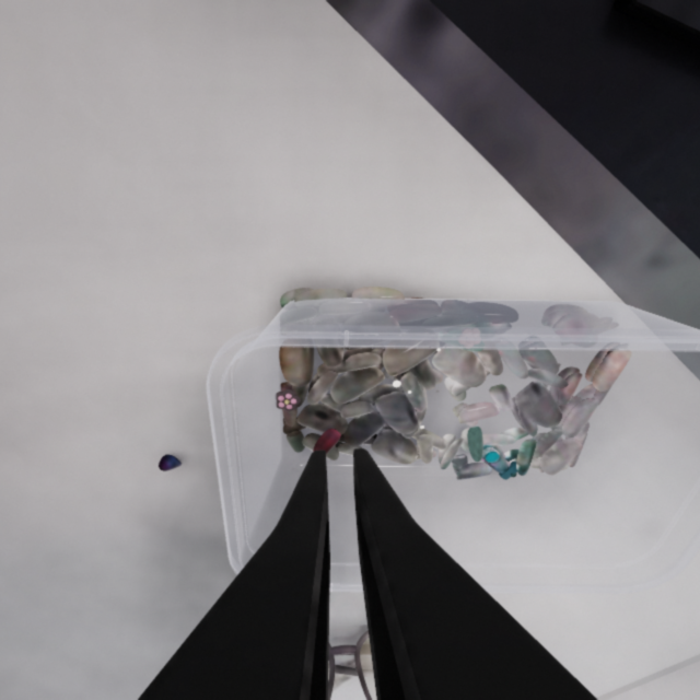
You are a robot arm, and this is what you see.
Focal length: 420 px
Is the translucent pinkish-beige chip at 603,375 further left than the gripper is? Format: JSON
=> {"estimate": false}
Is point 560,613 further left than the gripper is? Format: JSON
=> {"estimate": false}
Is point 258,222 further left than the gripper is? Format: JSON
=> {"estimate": true}
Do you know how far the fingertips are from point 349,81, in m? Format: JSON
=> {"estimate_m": 0.111}
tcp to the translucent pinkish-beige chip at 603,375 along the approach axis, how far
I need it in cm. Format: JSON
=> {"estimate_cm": 5.9}
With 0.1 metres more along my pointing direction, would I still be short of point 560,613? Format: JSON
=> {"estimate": false}
